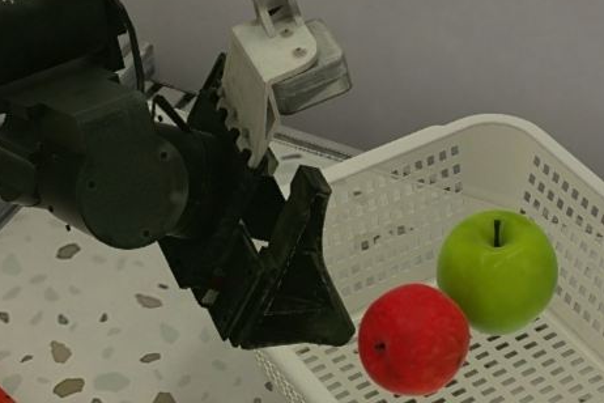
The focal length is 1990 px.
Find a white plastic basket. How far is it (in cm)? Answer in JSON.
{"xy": [497, 181], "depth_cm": 135.2}
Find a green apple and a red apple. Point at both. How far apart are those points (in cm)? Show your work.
Green apple: pixel (497, 246), depth ~ 129.2 cm
Red apple: pixel (422, 339), depth ~ 122.8 cm
Difference across the image ~ 7.3 cm
Depth difference = 129.2 - 122.8 = 6.4 cm
Total distance = sqrt(difference across the image**2 + depth difference**2) = sqrt(7.3**2 + 6.4**2) = 9.7 cm
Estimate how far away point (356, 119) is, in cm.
153.6
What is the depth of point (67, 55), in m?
0.981
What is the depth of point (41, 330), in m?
1.333
